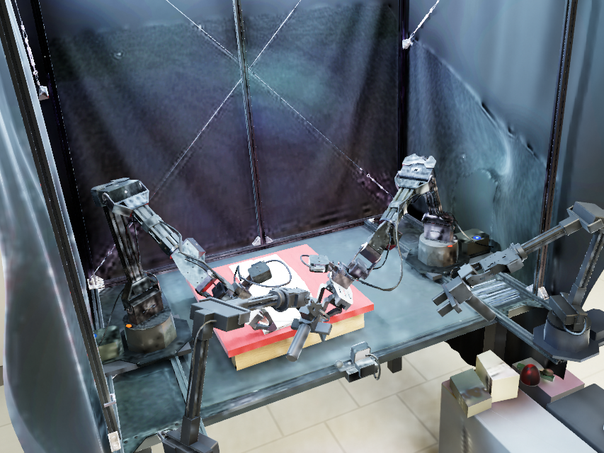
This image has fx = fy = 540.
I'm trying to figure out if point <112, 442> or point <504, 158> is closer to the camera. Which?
point <112, 442>

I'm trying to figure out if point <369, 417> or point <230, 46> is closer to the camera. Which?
point <230, 46>

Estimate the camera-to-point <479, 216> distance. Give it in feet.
about 6.2 feet

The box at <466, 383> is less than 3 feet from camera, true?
no

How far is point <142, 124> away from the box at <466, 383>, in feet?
about 4.1 feet

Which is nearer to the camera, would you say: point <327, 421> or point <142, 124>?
point <142, 124>

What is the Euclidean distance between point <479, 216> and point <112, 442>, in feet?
about 4.4 feet

